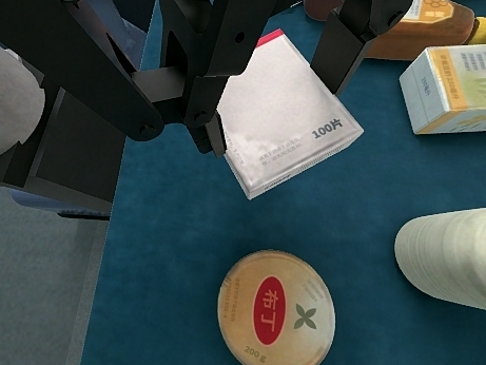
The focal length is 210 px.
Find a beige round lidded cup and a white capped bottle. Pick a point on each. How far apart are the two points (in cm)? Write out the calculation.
Beige round lidded cup: at (282, 291), depth ≈ 14.5 cm
White capped bottle: at (458, 250), depth ≈ 13.3 cm
Gap in the image plane ≈ 11.2 cm
Depth gap = 14.5 - 13.3 = 1.2 cm
Total distance = √(gap in the image plane² + depth gap²) = √(11.2² + 1.2²) = 11.3 cm
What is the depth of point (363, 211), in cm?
20.2
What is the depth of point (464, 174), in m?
0.20
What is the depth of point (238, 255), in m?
0.20
